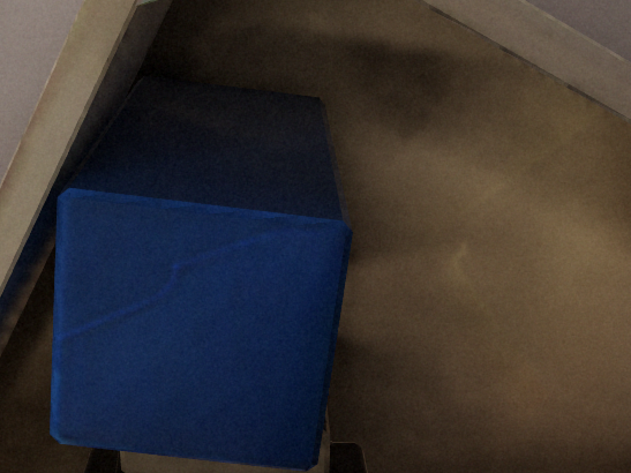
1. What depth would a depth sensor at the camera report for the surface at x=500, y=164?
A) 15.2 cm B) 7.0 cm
A) 15.2 cm
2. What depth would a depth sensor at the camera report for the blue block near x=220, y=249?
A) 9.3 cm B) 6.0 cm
A) 9.3 cm
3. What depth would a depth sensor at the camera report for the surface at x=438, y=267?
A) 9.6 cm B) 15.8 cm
B) 15.8 cm
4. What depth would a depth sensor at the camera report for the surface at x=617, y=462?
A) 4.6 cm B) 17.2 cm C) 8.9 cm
B) 17.2 cm
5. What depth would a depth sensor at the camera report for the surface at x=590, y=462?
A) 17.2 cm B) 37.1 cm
A) 17.2 cm
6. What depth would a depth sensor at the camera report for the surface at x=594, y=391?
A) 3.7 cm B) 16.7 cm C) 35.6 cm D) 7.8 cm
B) 16.7 cm
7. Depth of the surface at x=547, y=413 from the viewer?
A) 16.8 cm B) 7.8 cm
A) 16.8 cm
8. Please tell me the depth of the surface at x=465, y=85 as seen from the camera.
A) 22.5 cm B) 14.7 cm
B) 14.7 cm
